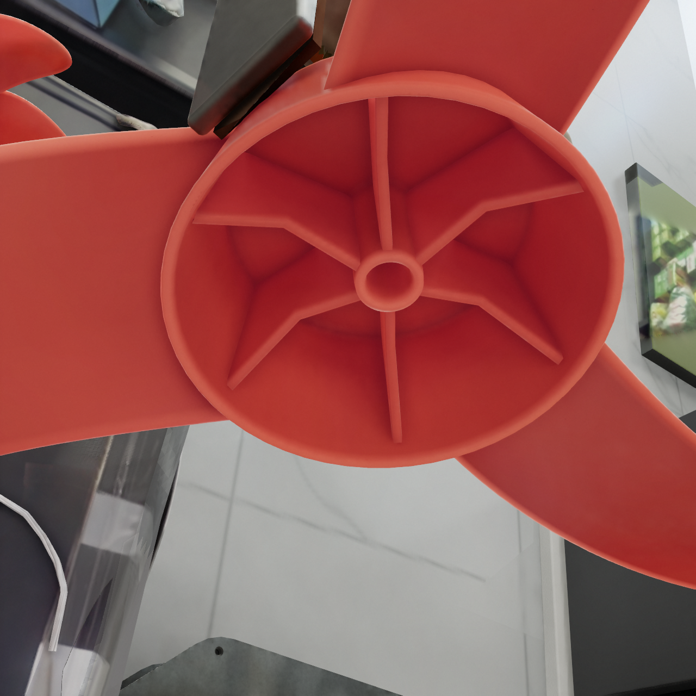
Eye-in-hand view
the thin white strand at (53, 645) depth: 0.532 m.
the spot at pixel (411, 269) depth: 0.139 m.
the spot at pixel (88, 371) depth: 0.156 m.
